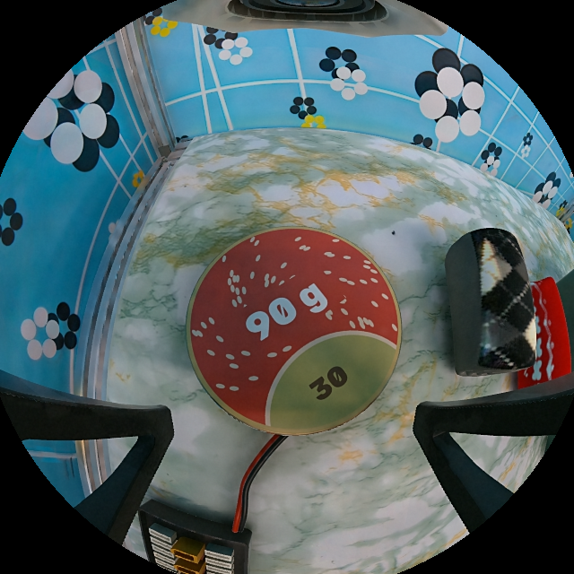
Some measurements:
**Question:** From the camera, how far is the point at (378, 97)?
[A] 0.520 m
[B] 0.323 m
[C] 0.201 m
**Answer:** [C] 0.201 m

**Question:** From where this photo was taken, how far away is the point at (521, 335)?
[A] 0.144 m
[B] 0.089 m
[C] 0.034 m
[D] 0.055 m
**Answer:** [D] 0.055 m

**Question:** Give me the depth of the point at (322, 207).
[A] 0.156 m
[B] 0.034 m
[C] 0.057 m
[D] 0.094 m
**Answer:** [A] 0.156 m

